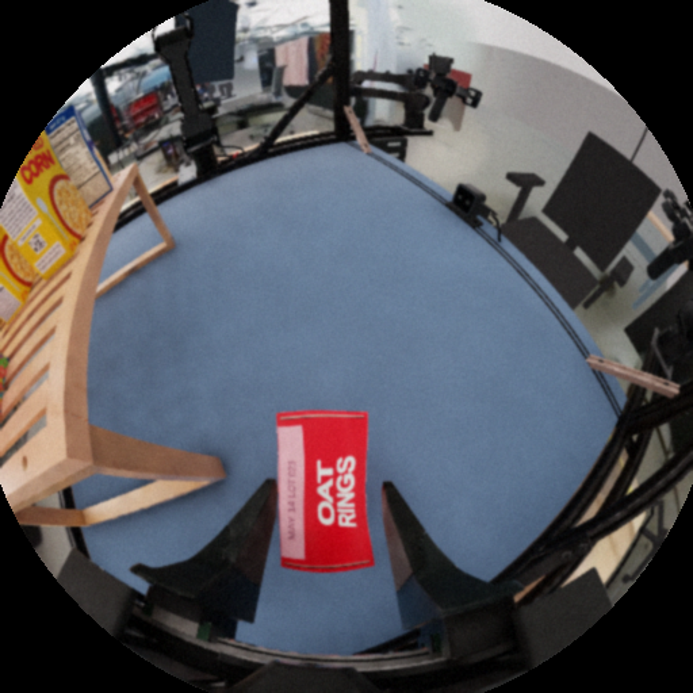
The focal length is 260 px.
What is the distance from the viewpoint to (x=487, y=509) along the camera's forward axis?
0.598 feet

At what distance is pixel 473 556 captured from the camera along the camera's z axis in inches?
6.34

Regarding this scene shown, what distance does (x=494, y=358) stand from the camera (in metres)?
0.25

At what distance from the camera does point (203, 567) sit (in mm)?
53

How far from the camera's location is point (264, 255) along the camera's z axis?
0.33 m

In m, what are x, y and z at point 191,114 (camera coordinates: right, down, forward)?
(-0.329, -0.493, 0.312)

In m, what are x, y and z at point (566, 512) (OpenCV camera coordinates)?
(0.237, 0.179, 0.161)

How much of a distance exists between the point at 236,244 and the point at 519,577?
530 mm

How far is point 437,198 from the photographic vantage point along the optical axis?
1.319 feet

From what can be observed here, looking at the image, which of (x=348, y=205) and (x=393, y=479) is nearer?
(x=393, y=479)

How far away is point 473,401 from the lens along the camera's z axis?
233 mm

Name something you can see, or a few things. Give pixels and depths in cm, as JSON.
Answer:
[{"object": "wooden slatted shelf", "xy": [175, 470], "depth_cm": 13.0}, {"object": "red cereal box", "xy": [336, 508], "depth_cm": 8.8}]

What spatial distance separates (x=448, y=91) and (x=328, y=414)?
0.82 m

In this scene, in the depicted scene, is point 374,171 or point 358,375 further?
point 374,171

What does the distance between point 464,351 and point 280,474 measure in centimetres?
23.1

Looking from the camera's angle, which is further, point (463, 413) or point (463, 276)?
point (463, 276)

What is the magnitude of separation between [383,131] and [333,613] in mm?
968

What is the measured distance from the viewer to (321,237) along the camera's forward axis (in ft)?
1.12
